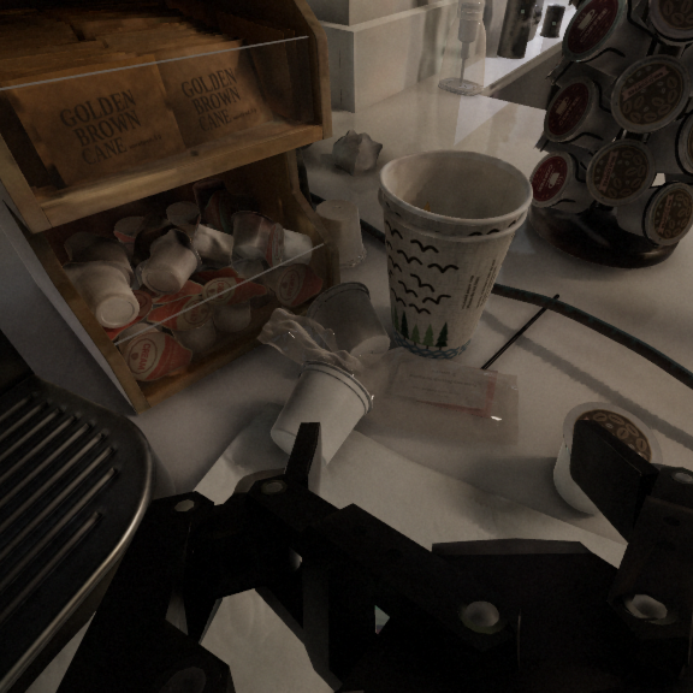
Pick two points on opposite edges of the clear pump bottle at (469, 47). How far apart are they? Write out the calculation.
True span ≈ 6.2 cm
Opposite edges: (446, 45), (485, 49)
Span in pixels = √((485 − 446)² + (49 − 45)²) = 39 px
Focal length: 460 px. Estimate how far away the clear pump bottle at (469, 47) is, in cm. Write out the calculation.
Depth = focal length × true span ÷ span in pixels = 460 × 6.2 ÷ 39 = 73.1 cm
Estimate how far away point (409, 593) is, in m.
0.071
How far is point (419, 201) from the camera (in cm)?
31.3
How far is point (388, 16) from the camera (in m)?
0.685
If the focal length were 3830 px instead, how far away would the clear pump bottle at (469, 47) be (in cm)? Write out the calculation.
Depth = focal length × true span ÷ span in pixels = 3830 × 6.2 ÷ 39 = 608.9 cm
